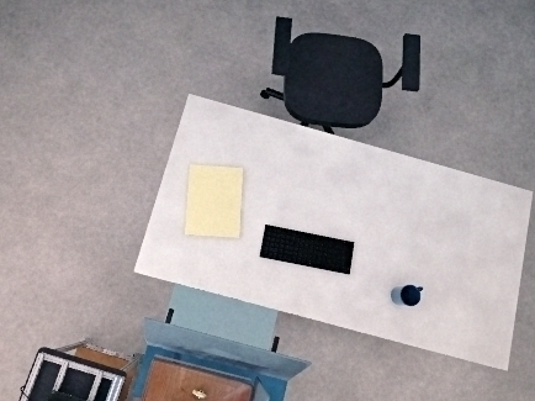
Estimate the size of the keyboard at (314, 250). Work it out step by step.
True span ≈ 35.8 cm
Edges: (262, 240), (352, 258)
Apparent span = √((352 - 262)² + (258 - 240)²) = 92 px
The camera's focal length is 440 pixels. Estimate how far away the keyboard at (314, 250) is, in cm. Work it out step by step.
Depth = focal length · true span / apparent span = 440 · 35.8 / 92 = 171.2 cm
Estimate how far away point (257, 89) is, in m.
2.602
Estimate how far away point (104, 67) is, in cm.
253.9
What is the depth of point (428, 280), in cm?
175.6
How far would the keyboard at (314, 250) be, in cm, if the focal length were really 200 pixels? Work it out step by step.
Depth = focal length · true span / apparent span = 200 · 35.8 / 92 = 77.8 cm
